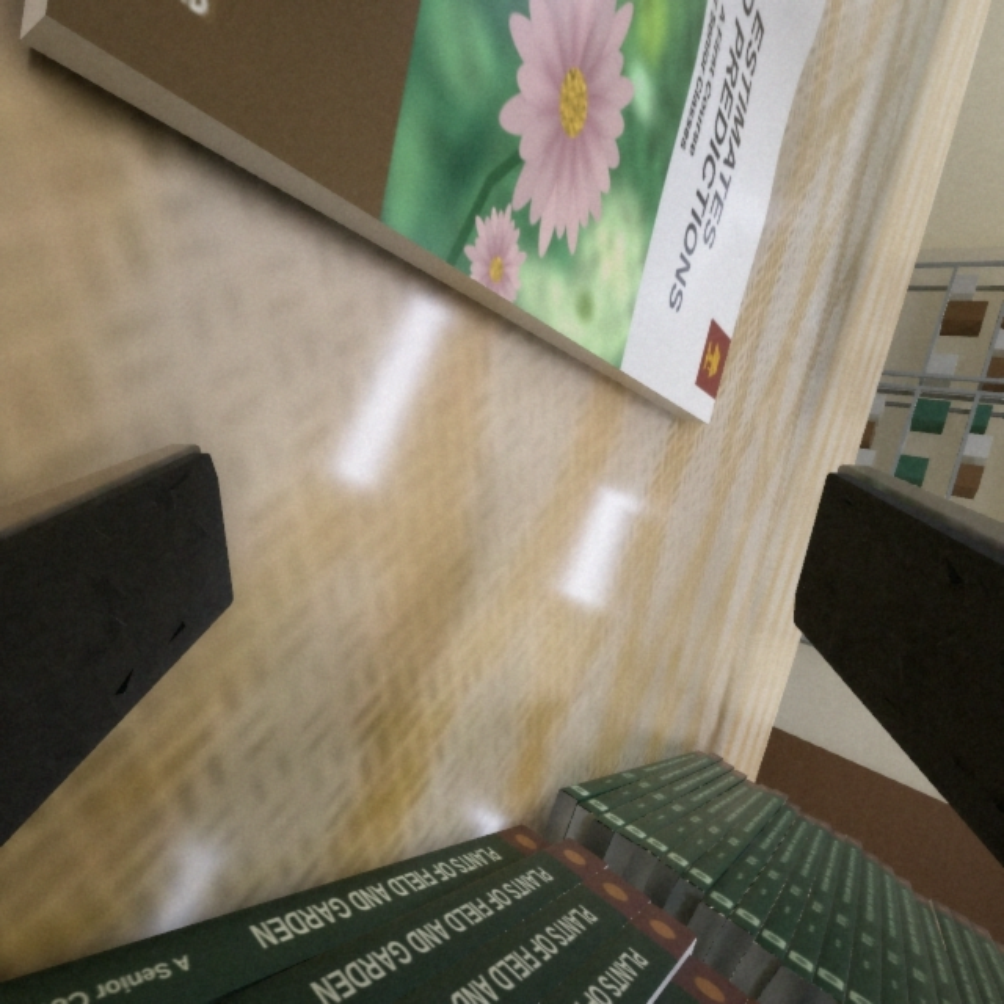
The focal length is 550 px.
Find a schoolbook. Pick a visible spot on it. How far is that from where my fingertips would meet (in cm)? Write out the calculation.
Where the fingertips would meet: pixel (513, 539), depth ≈ 8.0 cm
Schoolbook: pixel (454, 937), depth ≈ 15.4 cm
Forward = object depth - fingertip depth = 15.4 - 8.0 = 7.4 cm
Right of the fingertips ≈ -1.5 cm
Down from the fingertips ≈ 11.6 cm
Distance = √(forward² + right² + down²) = √(7.4² + (-1.5)² + 11.6²) = 13.8 cm
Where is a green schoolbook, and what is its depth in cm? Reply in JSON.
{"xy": [716, 905], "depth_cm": 22.6}
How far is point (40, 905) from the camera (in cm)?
10.1
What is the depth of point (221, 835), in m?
0.128
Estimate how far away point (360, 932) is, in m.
0.144
